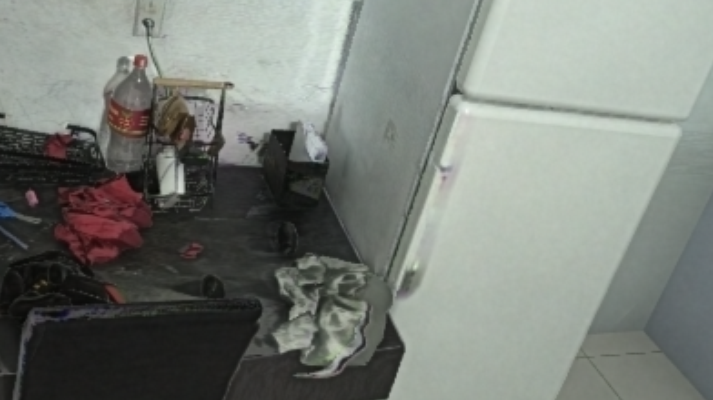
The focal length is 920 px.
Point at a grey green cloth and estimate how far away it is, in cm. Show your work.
Pixel: (341, 322)
Endpoints: (289, 314), (385, 320)
Apparent size = √((385 - 289)² + (320 - 314)²) = 96 px
Physical size ≈ 22.3 cm
Distance = focal length × physical size / apparent size = 920 × 22.3 / 96 = 213.7 cm
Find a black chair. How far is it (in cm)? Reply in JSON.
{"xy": [148, 370], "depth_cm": 176.9}
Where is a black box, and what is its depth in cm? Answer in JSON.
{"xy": [297, 180], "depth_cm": 249.3}
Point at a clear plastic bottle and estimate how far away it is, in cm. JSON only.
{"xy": [124, 104], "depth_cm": 233.8}
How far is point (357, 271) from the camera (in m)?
2.159
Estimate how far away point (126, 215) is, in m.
2.219
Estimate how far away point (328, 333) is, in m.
2.015
